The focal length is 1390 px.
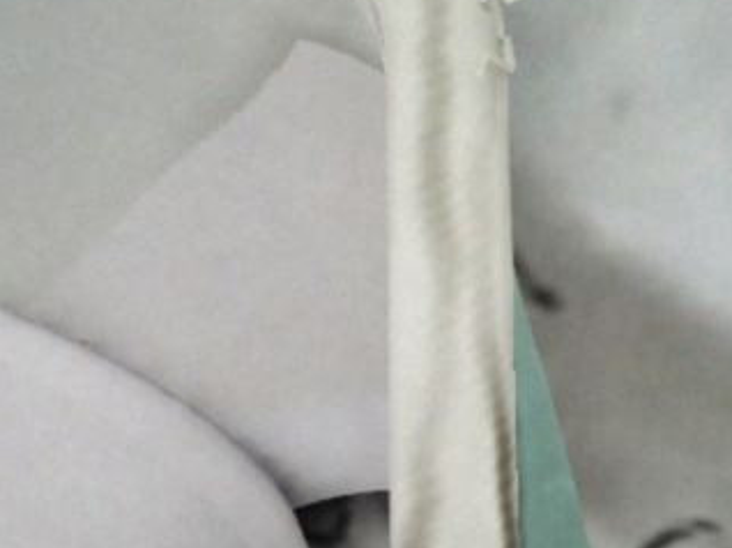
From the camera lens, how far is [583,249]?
0.500 feet

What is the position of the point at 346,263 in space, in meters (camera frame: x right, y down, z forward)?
(-0.002, -0.001, 0.161)

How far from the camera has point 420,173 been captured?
0.107 meters

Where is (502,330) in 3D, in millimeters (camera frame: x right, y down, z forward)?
(10, 4, 103)

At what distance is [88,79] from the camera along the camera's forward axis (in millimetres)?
163

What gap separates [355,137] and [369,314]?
24 mm

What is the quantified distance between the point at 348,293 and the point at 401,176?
0.056m

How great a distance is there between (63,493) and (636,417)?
7.3cm

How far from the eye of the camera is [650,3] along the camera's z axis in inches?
5.36

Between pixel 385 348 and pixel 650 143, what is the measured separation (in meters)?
0.042

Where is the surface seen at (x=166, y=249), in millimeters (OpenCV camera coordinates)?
(-24, -3, 172)

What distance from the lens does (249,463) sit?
182 mm

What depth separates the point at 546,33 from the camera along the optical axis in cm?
14.3

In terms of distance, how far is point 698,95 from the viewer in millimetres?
137

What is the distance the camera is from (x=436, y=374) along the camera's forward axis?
102mm

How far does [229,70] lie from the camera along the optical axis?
15.4 cm
